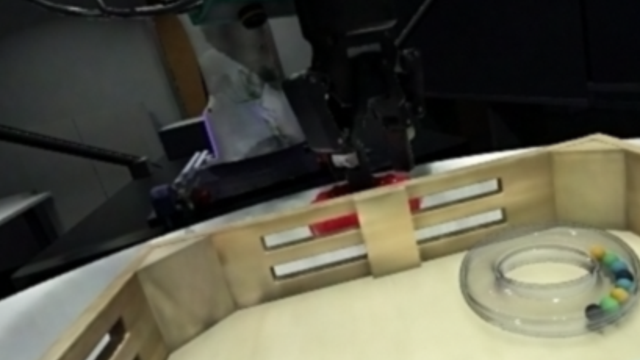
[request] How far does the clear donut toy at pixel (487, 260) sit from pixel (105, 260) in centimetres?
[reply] Roughly 36.5 cm in a straight line.
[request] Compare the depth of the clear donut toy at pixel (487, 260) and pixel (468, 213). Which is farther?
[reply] Pixel (468, 213).
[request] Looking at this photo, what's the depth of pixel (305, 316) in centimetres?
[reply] 24.5 cm or so.
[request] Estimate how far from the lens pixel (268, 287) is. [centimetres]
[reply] 27.0 cm from the camera.
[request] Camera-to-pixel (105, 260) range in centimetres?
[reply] Looks like 44.3 cm.
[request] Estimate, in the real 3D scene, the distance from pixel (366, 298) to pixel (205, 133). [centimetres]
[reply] That's roughly 115.2 cm.
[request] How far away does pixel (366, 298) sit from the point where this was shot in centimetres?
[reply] I'd estimate 24.5 cm.
